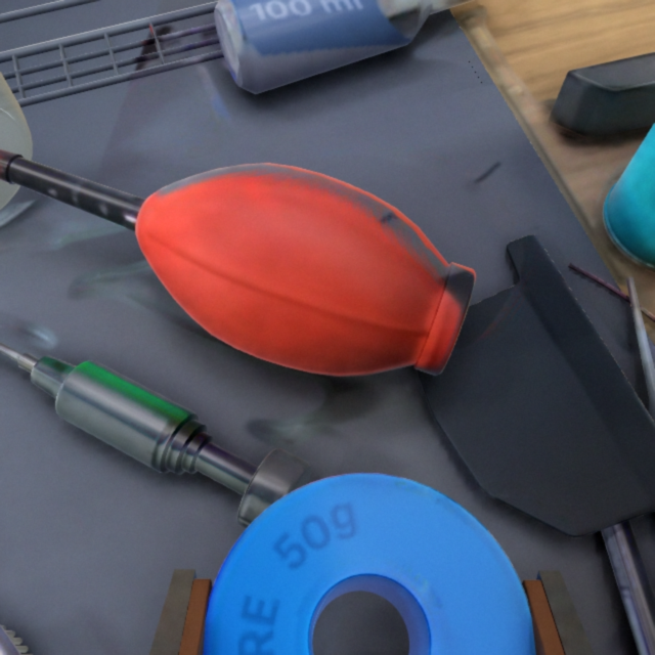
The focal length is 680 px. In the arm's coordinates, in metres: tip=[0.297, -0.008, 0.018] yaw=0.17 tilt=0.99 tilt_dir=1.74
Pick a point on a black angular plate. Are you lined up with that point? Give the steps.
Black angular plate: pixel (523, 378)
Where the gripper would land if lowered vertically: (353, 617)
Offset right in the picture ≈ 0.053 m
Offset up in the picture ≈ 0.066 m
Picture right, in the arm's axes = (cos(yaw), sin(yaw)) = (cos(0.17), sin(0.17)) = (0.986, 0.169)
Picture up, in the arm's axes = (-sin(yaw), cos(yaw)) = (-0.169, 0.986)
Move = offset right × picture right + offset up × picture up = 0.053 × (0.986, 0.169) + 0.066 × (-0.169, 0.986) = (0.041, 0.074) m
Goal = tip + move = (0.297, -0.008) + (0.041, 0.074) = (0.338, 0.066) m
Distance to move = √(0.041² + 0.074²) = 0.085 m
Lined up (within 0.02 m)? 0.085 ≥ 0.02, so no
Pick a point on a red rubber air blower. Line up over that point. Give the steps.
Red rubber air blower: pixel (239, 270)
Where the gripper would land if lowered vertically: (353, 617)
Offset right in the picture ≈ -0.029 m
Offset up in the picture ≈ 0.079 m
Picture right, in the arm's axes = (cos(yaw), sin(yaw)) = (cos(0.17), sin(0.17)) = (0.986, 0.169)
Picture up, in the arm's axes = (-sin(yaw), cos(yaw)) = (-0.169, 0.986)
Move = offset right × picture right + offset up × picture up = -0.029 × (0.986, 0.169) + 0.079 × (-0.169, 0.986) = (-0.042, 0.073) m
Goal = tip + move = (0.297, -0.008) + (-0.042, 0.073) = (0.255, 0.065) m
Distance to move = √((-0.042)² + 0.073²) = 0.084 m
Already lined up (within 0.02 m)? 0.084 ≥ 0.02, so no
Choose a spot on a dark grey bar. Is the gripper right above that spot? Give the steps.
Dark grey bar: pixel (620, 95)
Where the gripper would land if lowered vertically: (353, 617)
Offset right in the picture ≈ 0.096 m
Offset up in the picture ≈ 0.167 m
Picture right, in the arm's axes = (cos(yaw), sin(yaw)) = (cos(0.17), sin(0.17)) = (0.986, 0.169)
Picture up, in the arm's axes = (-sin(yaw), cos(yaw)) = (-0.169, 0.986)
Move = offset right × picture right + offset up × picture up = 0.096 × (0.986, 0.169) + 0.167 × (-0.169, 0.986) = (0.066, 0.181) m
Goal = tip + move = (0.297, -0.008) + (0.066, 0.181) = (0.363, 0.173) m
Distance to move = √(0.066² + 0.181²) = 0.193 m
Lined up (within 0.02 m)? 0.193 ≥ 0.02, so no
